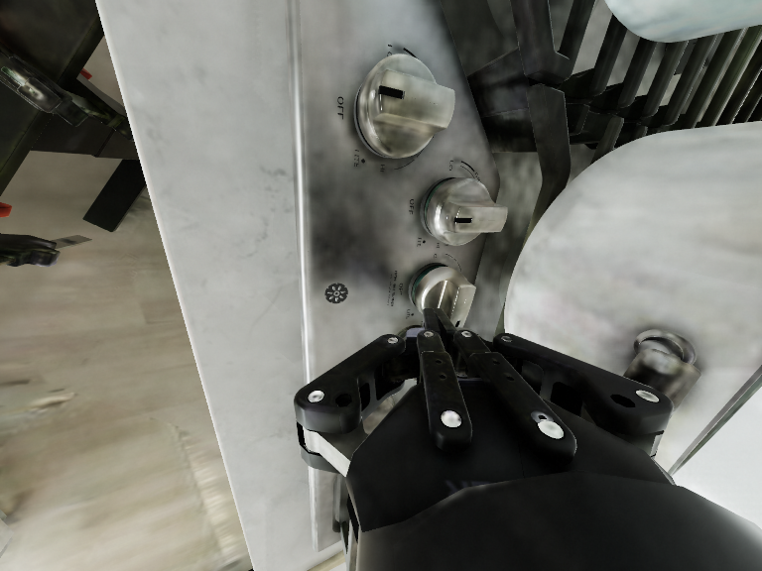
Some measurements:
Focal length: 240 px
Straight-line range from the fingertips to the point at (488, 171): 115 mm.
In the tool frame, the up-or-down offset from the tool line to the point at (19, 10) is 226 mm up.
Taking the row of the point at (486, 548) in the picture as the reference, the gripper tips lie above it.
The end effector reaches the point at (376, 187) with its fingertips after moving 39 mm to the left, 88 mm up and 8 mm forward.
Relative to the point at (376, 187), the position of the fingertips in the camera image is lower.
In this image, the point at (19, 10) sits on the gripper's left.
